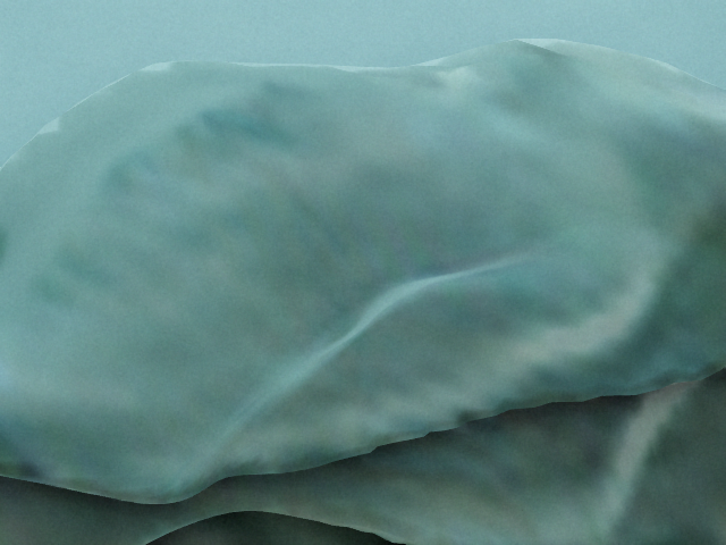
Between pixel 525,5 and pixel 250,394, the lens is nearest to pixel 250,394.
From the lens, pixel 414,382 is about 389 mm away.
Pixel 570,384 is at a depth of 388 mm.
